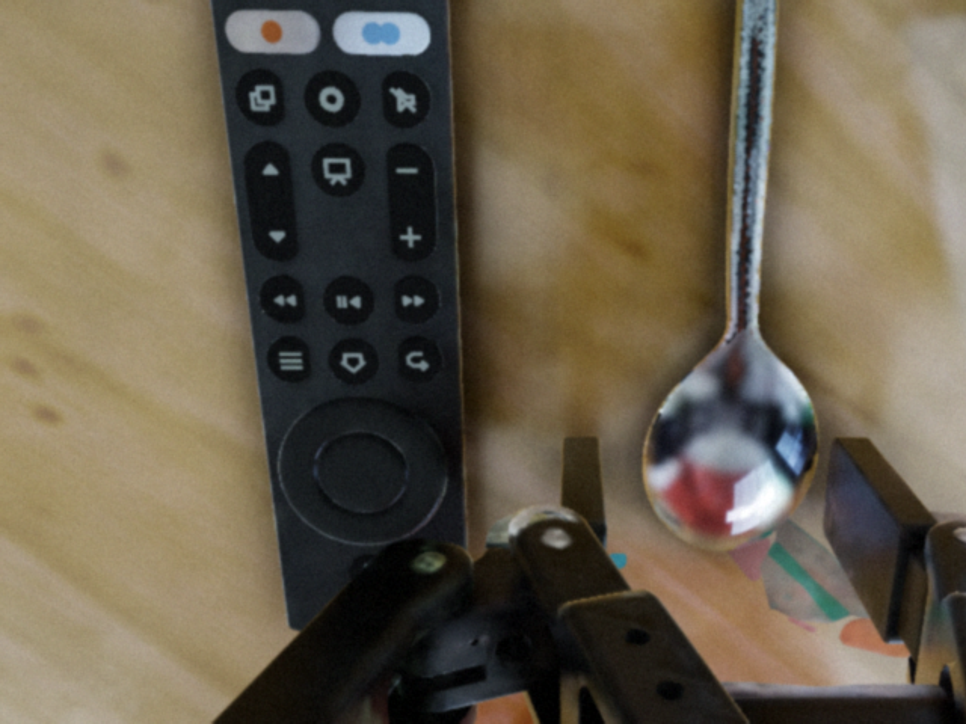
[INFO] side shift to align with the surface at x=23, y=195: Left by 13 cm.
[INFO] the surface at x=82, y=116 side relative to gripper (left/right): Left.
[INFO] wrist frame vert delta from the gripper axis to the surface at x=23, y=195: Up by 6 cm.
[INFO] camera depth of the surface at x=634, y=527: 18 cm.
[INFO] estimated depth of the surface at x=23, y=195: 16 cm.
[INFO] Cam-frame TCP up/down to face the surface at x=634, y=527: Down.
